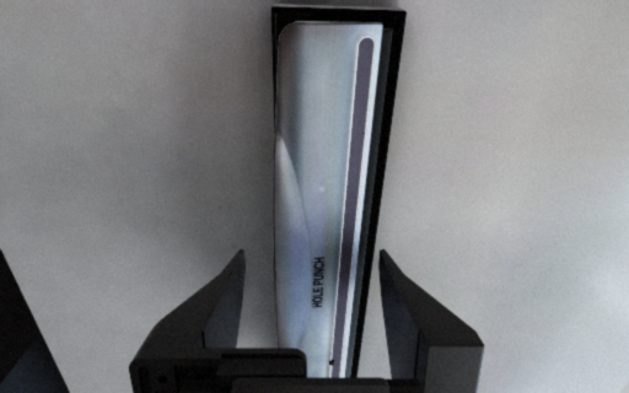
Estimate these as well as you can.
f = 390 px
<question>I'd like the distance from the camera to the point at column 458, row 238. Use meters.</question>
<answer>About 0.239 meters</answer>
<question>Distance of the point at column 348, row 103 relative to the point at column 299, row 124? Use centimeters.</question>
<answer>About 2.1 centimeters</answer>
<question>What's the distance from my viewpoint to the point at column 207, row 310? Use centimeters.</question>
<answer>About 15.7 centimeters</answer>
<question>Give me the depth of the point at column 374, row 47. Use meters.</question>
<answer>About 0.146 meters</answer>
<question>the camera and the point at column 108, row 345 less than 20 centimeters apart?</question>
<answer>Nope</answer>
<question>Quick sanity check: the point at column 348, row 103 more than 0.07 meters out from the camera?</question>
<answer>Yep</answer>
